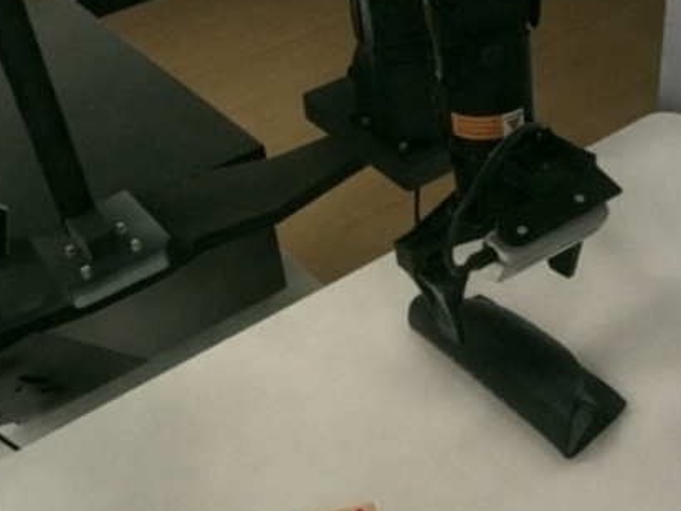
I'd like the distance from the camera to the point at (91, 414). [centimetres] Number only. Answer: 73.6
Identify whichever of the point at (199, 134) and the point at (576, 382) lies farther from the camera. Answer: point at (199, 134)
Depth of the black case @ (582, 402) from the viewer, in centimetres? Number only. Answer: 63.2
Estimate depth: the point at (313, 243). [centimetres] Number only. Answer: 212.7
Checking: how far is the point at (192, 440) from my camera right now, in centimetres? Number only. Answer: 70.1
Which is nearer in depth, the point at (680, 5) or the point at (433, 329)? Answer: point at (433, 329)
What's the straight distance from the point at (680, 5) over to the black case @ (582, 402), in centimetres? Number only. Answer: 48.3
